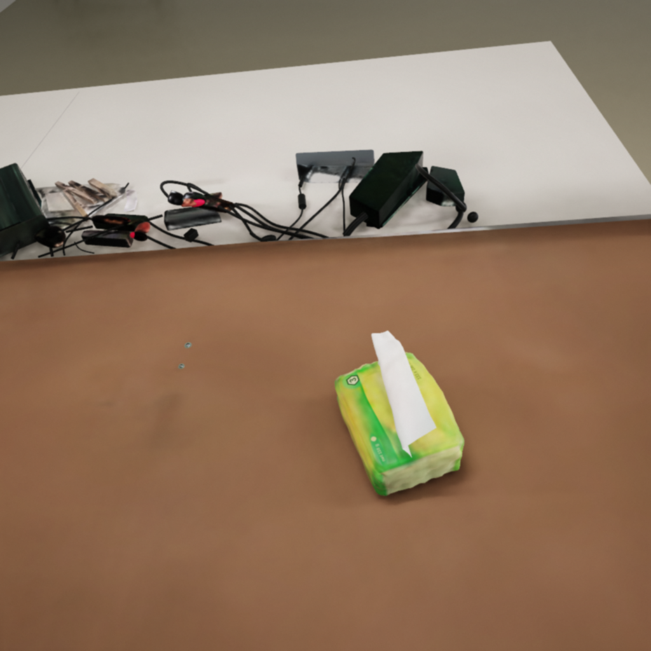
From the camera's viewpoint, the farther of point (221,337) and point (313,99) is point (313,99).
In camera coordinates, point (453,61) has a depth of 49.5 inches.
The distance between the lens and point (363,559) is 19.6 inches.
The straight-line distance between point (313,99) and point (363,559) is 40.6 inches.
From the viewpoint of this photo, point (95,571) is 20.4 inches away.
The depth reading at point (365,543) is 20.0 inches.
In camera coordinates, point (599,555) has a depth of 18.8 inches.
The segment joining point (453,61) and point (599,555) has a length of 45.6 inches.
